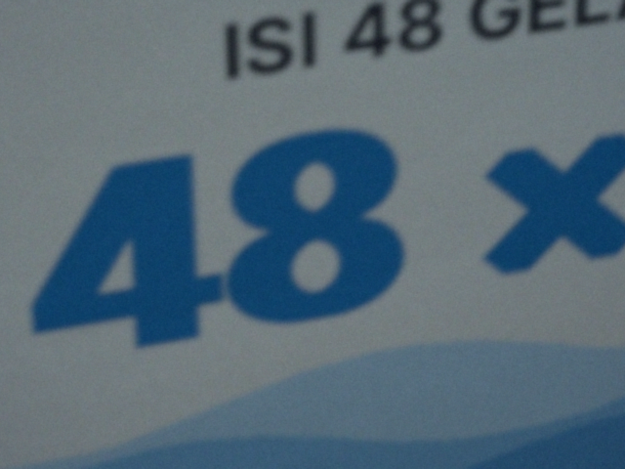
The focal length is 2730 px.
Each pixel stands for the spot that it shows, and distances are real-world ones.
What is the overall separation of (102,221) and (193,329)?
0.101 feet

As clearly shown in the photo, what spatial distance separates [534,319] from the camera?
527 millimetres

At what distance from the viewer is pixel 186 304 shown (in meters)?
0.50

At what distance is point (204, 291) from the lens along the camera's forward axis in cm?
50.1

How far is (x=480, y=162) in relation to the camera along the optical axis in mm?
505

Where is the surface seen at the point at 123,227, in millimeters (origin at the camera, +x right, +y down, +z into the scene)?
(-34, -1, 489)

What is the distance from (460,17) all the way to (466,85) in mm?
14

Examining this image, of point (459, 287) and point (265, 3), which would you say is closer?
point (265, 3)

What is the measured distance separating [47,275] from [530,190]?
9.2 cm

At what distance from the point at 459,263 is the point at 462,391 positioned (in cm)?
3.0

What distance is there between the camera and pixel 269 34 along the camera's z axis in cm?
47.8

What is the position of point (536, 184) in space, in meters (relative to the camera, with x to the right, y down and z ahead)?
(0.042, -0.009, 0.511)

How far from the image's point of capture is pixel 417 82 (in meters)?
0.49

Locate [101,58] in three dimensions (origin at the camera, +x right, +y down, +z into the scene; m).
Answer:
(-0.036, -0.030, 0.471)

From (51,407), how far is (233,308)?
38mm

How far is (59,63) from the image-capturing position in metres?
0.47

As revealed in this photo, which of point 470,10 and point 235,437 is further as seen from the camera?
point 235,437

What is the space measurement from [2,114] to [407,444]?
11.4cm

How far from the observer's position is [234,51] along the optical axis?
0.48 m

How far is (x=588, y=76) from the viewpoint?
1.649 feet
